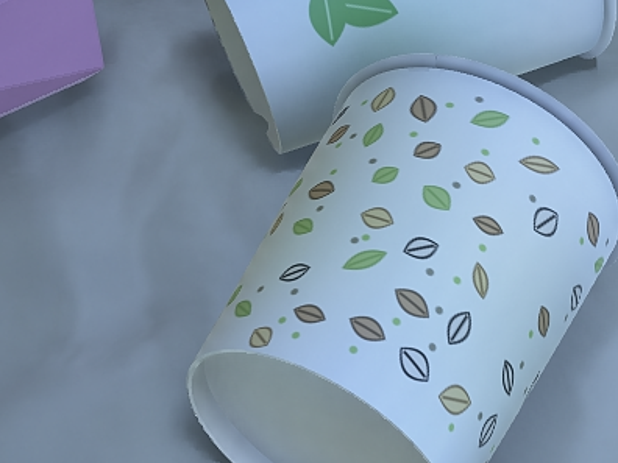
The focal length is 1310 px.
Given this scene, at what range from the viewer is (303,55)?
283 millimetres

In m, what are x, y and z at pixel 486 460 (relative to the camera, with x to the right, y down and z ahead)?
(0.031, 0.040, 0.230)

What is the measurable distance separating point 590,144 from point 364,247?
5.0cm

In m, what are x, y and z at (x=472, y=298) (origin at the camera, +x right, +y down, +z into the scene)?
(0.028, 0.012, 0.223)

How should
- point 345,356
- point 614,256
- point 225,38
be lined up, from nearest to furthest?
point 345,356, point 614,256, point 225,38

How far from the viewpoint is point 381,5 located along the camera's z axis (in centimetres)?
28.2

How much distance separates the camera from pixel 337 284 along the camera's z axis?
0.727ft

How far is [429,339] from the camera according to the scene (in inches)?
8.59

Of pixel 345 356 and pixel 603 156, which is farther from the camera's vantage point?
pixel 603 156

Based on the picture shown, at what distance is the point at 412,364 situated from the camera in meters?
0.216

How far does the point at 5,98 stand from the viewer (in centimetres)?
30.6

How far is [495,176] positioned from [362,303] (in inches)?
1.40

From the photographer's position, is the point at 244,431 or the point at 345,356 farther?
the point at 244,431

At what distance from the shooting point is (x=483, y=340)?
0.223m

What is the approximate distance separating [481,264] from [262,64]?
81mm

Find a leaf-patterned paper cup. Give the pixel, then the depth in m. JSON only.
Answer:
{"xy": [409, 290], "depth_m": 0.221}

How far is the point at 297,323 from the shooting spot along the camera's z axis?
219 millimetres

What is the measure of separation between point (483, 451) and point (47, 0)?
0.484 feet
